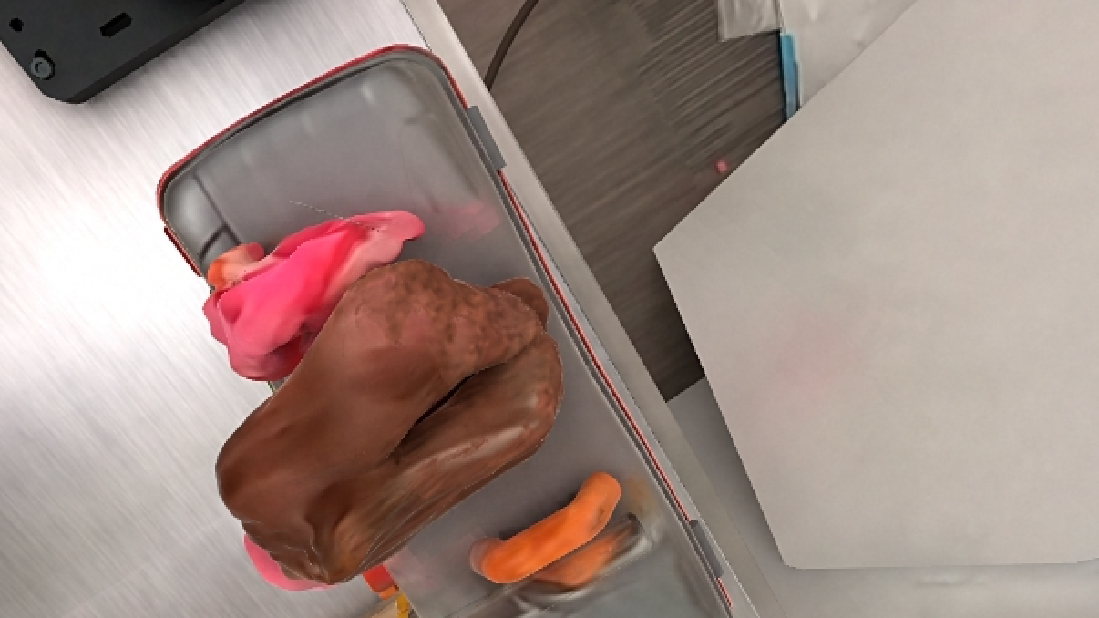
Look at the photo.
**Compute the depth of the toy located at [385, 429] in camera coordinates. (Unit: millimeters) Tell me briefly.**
Its depth is about 139mm.

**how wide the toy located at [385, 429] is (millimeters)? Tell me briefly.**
Probably around 83mm.

